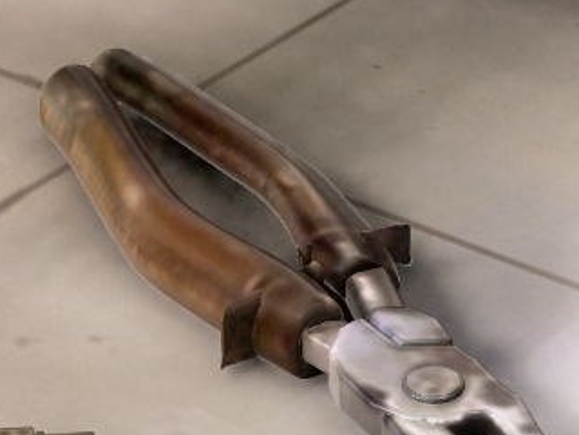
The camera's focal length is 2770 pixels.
> Camera-to-pixel (69,151) range?
[A] 18.6 cm [B] 65.7 cm [C] 35.0 cm [D] 9.9 cm
B
> depth from camera for pixel (102,167)
[A] 43.8 cm [B] 63.7 cm [C] 30.2 cm
B
> How far does pixel (350,303) lie from the point of view of this shot?
[A] 59.7 cm [B] 12.7 cm [C] 27.6 cm [D] 129.4 cm
A
> What's the distance from my viewpoint to pixel (299,191)?
[A] 62.3 cm [B] 114.6 cm
A
> Is the camera more than 30 cm away from pixel (303,180)?
[A] No [B] Yes
B
> Does pixel (210,102) fall at a range of less than 200 cm from the camera?
[A] No [B] Yes
B
> Estimate the camera's range to pixel (225,289).
[A] 59.3 cm [B] 28.4 cm
A
> If you measured straight from pixel (102,167) to pixel (299,191) with a ruler, what would you get?
[A] 4.8 cm [B] 8.4 cm
A
